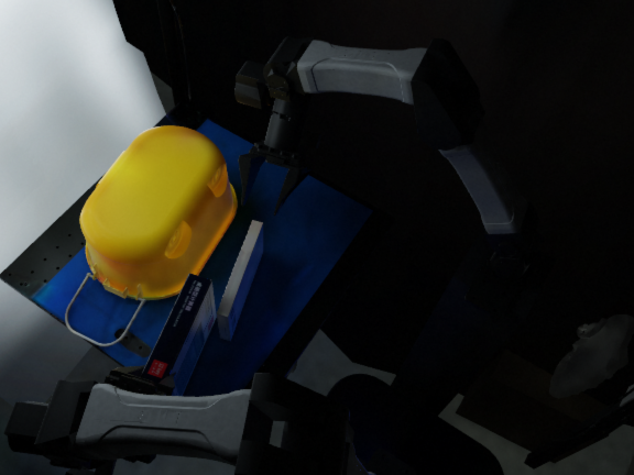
From the lens, the yellow basin seen at (165, 217) is about 99.1 centimetres away.
The camera sees the calculator box seen at (178, 327) at a depth of 90.4 centimetres.
Weighing the sack seen at (583, 373) against the surface at (452, 129) for camera distance, the nearer is the surface at (452, 129).
Between the surface at (277, 397) and the surface at (223, 232), the more distant from the lens is the surface at (223, 232).
The nearer to the camera, of the surface at (189, 124) and the surface at (546, 400), is the surface at (189, 124).
The estimated distance from the calculator box seen at (178, 327) to the sack seen at (583, 373) is 84.8 centimetres.
Looking at the surface at (237, 240) and the surface at (425, 384), what sits nearer the lens is the surface at (237, 240).
